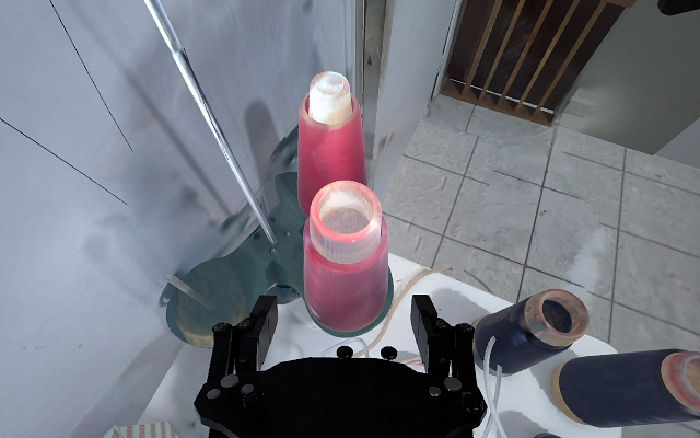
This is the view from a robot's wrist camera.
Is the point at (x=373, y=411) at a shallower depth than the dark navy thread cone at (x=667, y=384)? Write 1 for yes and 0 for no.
1
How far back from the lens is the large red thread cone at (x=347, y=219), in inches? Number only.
9.6
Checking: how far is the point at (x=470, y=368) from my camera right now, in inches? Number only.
4.9
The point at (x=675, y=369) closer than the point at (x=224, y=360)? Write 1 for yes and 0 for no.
0
